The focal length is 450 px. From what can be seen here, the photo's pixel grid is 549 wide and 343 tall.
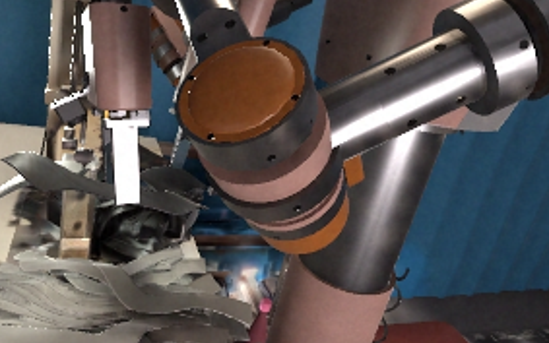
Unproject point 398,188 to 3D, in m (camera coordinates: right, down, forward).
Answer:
(0.171, 0.024, 0.620)

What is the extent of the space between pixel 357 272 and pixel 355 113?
49.3 centimetres

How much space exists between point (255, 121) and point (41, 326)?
1.289 ft

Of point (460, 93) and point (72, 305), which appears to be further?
point (72, 305)

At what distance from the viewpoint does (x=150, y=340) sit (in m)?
0.472

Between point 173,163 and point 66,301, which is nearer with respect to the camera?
point 66,301

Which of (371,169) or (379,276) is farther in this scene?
(379,276)

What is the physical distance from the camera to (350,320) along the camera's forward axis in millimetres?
690

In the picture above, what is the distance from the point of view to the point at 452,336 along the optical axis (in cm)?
124.1

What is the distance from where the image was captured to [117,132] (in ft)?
1.261

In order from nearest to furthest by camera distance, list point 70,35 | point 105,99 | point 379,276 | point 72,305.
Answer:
point 105,99 < point 72,305 < point 70,35 < point 379,276

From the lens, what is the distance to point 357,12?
569 mm

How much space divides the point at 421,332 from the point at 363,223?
0.739 m

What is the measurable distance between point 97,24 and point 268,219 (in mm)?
226

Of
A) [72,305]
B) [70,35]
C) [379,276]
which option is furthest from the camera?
[379,276]

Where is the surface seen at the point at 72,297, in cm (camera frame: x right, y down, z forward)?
(-22.6, 14.1, 49.7)

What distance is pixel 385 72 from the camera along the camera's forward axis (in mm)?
220

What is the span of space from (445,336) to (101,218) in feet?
3.238

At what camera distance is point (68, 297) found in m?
0.493

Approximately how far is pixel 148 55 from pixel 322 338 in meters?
0.525

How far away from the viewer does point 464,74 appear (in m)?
0.216

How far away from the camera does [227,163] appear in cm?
19.2

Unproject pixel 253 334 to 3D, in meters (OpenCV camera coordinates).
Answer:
(-0.070, 0.534, 1.467)
